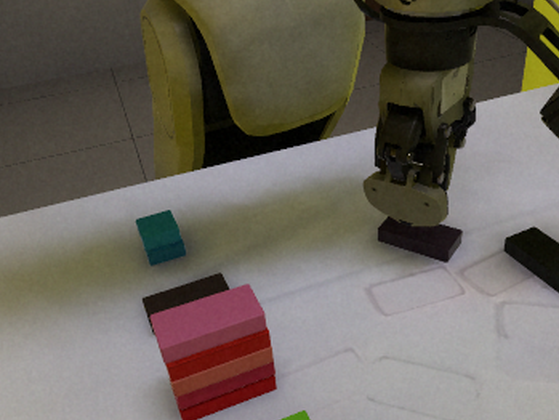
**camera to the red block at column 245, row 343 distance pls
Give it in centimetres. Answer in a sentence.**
The red block at column 245, row 343 sits about 34.8 centimetres away.

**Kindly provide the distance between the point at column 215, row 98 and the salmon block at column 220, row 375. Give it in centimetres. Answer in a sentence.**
That's roughly 40.1 centimetres.

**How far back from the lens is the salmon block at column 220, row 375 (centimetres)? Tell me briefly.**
Around 35.3 centimetres.

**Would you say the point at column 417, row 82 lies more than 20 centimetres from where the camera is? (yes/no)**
Yes

